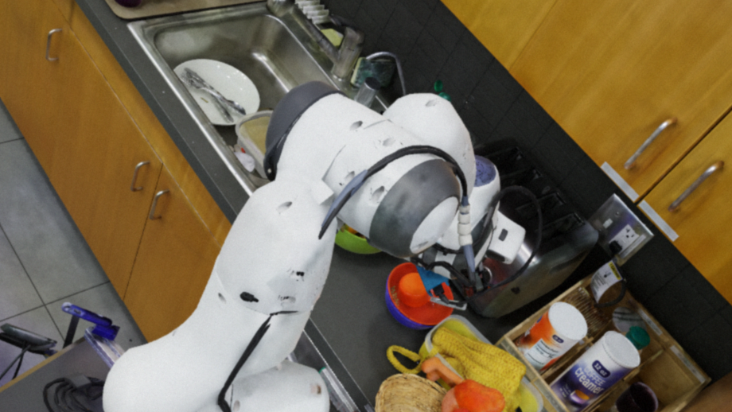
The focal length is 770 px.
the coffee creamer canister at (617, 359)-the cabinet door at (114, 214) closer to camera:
the coffee creamer canister
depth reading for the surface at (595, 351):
1.40 meters
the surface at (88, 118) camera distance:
1.95 meters
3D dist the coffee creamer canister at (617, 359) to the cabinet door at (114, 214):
1.29 meters
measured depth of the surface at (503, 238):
1.22 meters
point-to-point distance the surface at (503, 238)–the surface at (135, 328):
1.37 meters
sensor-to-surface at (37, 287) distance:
2.18 meters
